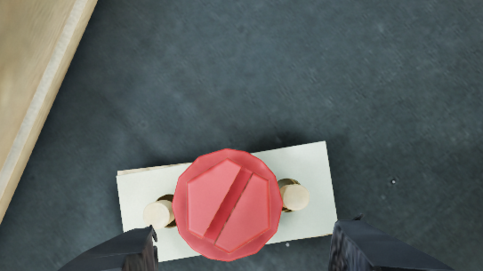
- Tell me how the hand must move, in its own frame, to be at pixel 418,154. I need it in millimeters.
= right: 66, down: 19, forward: 92
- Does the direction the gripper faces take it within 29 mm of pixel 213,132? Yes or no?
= Yes.
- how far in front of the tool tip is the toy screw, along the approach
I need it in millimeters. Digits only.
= 40
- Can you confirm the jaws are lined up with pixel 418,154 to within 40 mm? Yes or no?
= No.
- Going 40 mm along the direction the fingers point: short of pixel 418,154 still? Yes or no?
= Yes.
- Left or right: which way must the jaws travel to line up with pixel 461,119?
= right
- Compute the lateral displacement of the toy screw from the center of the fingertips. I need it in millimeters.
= left: 1
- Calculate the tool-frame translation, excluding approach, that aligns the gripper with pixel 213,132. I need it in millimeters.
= left: 10, down: 11
